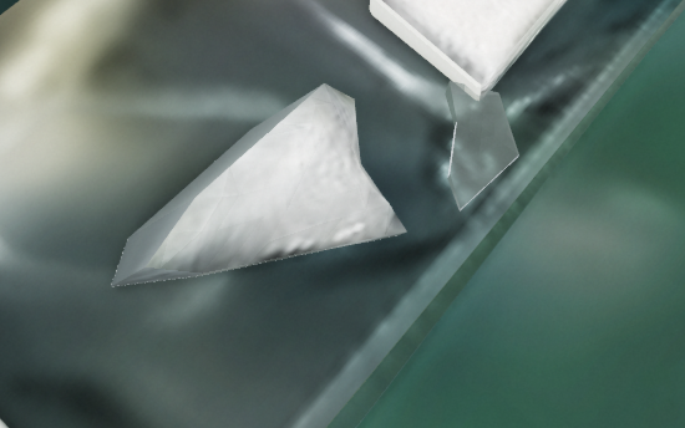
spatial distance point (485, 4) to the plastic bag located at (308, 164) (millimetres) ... 191
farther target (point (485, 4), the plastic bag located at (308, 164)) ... point (485, 4)
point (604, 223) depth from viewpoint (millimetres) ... 528
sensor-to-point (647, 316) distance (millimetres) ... 505
